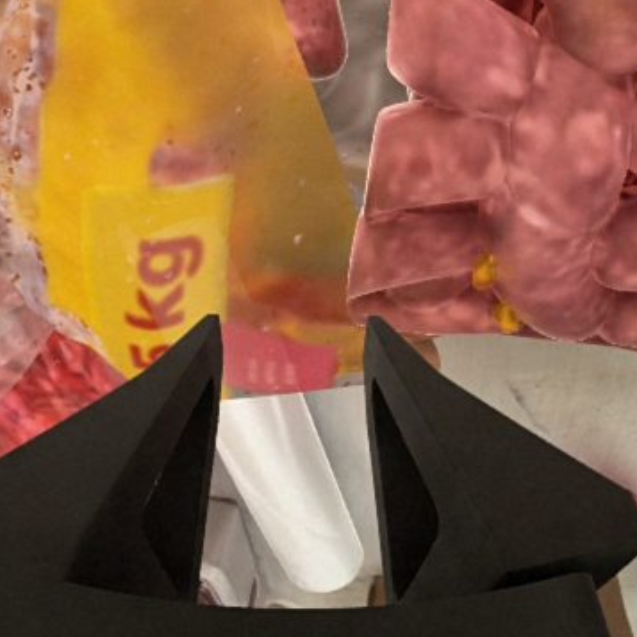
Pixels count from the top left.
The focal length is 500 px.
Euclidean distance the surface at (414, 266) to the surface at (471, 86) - 7.1 centimetres
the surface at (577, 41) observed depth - 11.5 centimetres
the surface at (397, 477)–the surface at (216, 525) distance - 33.7 centimetres
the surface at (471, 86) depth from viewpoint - 13.6 centimetres
